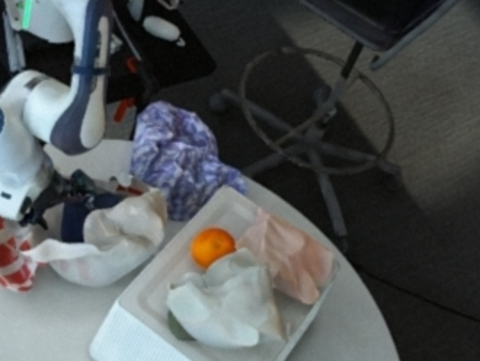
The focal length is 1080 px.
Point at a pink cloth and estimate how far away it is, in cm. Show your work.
Position in the image: (285, 245)
Edges: (247, 230), (325, 284)
Apparent span = sqrt((325 - 247)^2 + (284 - 230)^2) = 95 px
True span ≈ 16.7 cm
Depth = focal length * true span / apparent span = 1080 * 16.7 / 95 = 189.9 cm
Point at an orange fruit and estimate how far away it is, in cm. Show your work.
Position in the image: (204, 249)
Edges: (193, 257), (229, 234)
Apparent span = sqrt((229 - 193)^2 + (257 - 234)^2) = 43 px
True span ≈ 7.4 cm
Depth = focal length * true span / apparent span = 1080 * 7.4 / 43 = 185.9 cm
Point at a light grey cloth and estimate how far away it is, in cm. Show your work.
Position in the image: (245, 291)
Edges: (186, 329), (273, 290)
Apparent span = sqrt((273 - 186)^2 + (329 - 290)^2) = 95 px
True span ≈ 15.5 cm
Depth = focal length * true span / apparent span = 1080 * 15.5 / 95 = 176.2 cm
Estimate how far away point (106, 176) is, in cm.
212.2
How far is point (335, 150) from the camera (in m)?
3.216
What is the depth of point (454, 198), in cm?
341.1
